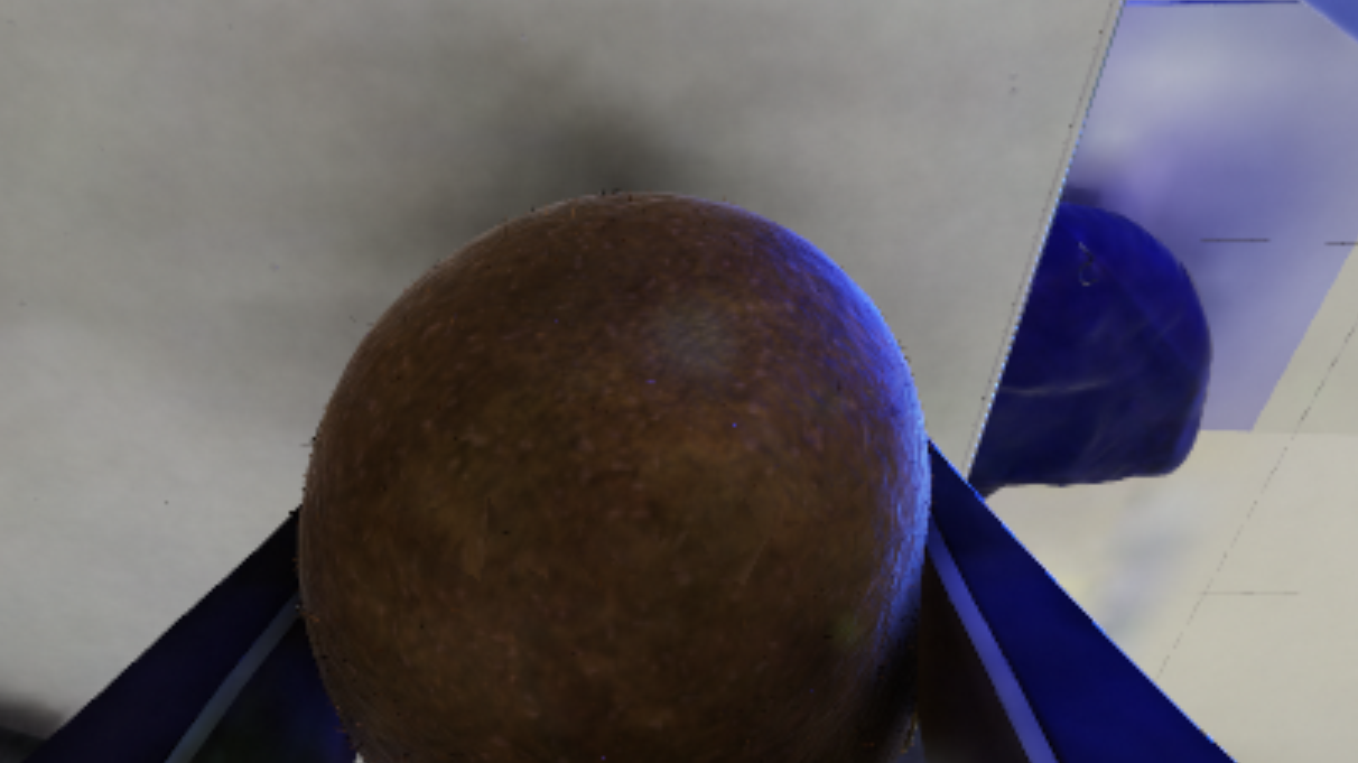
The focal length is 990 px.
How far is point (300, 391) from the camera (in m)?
0.137
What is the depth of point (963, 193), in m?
0.120
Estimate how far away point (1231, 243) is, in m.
1.052
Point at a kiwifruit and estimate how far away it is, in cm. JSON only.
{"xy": [556, 418], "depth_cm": 6.9}
